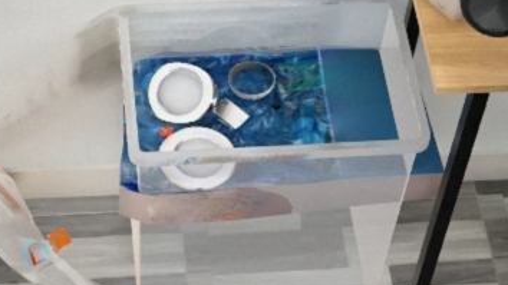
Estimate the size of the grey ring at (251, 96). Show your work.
Real span ≈ 8.2 cm
Edges: (228, 80), (275, 80)
Span in pixels = 275 - 228 = 47 px
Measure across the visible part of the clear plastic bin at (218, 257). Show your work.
Real span ≈ 45.9 cm
Edges: (136, 166), (426, 148)
Span in pixels = √((426 - 136)² + (166 - 148)²) = 291 px
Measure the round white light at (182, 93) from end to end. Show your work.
Real span ≈ 13.1 cm
Edges: (140, 93), (218, 93)
Span in pixels = 218 - 140 = 78 px
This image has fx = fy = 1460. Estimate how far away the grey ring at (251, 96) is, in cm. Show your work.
Distance from the camera = focal length × real span / span in pixels = 1460 × 8.2 / 47 = 254.7 cm
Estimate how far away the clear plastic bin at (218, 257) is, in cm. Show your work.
Distance from the camera = focal length × real span / span in pixels = 1460 × 45.9 / 291 = 230.3 cm
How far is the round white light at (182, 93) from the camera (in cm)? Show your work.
Distance from the camera = focal length × real span / span in pixels = 1460 × 13.1 / 78 = 245.2 cm
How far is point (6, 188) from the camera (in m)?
2.505
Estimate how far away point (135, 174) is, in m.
2.389
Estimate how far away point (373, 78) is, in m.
2.553
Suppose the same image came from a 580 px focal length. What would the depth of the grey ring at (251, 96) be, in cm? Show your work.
Distance from the camera = focal length × real span / span in pixels = 580 × 8.2 / 47 = 101.2 cm
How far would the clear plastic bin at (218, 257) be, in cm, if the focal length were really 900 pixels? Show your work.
Distance from the camera = focal length × real span / span in pixels = 900 × 45.9 / 291 = 142.0 cm
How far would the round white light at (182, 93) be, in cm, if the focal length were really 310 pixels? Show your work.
Distance from the camera = focal length × real span / span in pixels = 310 × 13.1 / 78 = 52.1 cm
